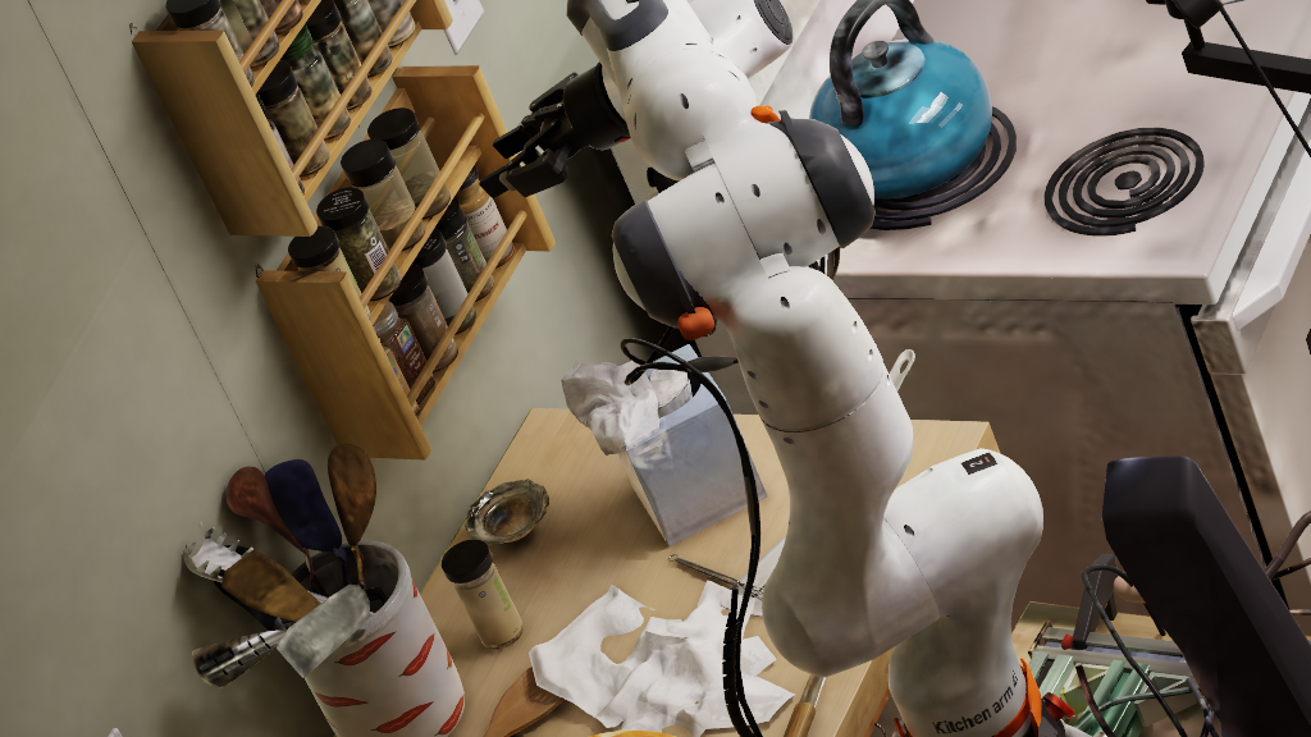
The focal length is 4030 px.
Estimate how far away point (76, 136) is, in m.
3.596
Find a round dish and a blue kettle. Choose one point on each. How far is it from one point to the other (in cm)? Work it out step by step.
Round dish: pixel (530, 503), depth ≈ 410.9 cm
Blue kettle: pixel (919, 151), depth ≈ 425.1 cm
Difference across the image ≈ 54.7 cm
Depth difference = 425.1 − 410.9 = 14.2 cm
Distance = √(difference across the image² + depth difference²) = √(54.7² + 14.2²) = 56.5 cm
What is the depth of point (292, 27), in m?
3.759
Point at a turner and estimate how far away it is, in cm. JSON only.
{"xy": [304, 657], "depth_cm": 367.7}
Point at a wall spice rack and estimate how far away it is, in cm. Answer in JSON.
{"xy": [188, 69], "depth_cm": 365.6}
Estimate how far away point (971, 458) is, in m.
3.361
